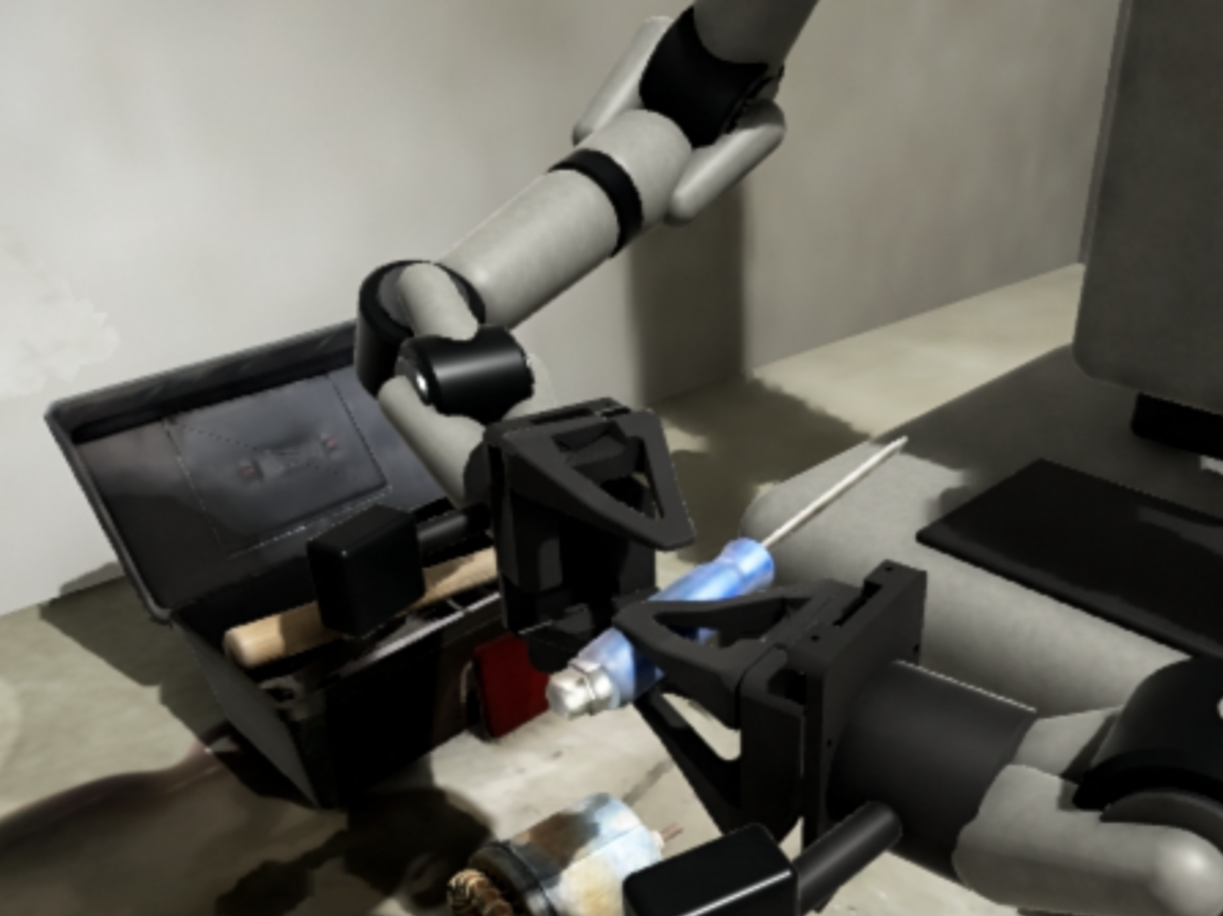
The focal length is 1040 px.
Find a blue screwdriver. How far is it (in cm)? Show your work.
Location: (626, 678)
Endpoints: (578, 657), (622, 708)
Span in pixels = √((622 - 578)² + (708 - 657)²) = 67 px
Physical span ≈ 2.3 cm
Distance from the camera = focal length × physical span / span in pixels = 1040 × 2.3 / 67 = 35.7 cm
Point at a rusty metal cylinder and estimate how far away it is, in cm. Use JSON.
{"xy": [568, 862], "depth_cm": 56.8}
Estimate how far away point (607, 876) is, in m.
0.57
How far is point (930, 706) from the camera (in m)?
0.30
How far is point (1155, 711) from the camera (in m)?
0.26
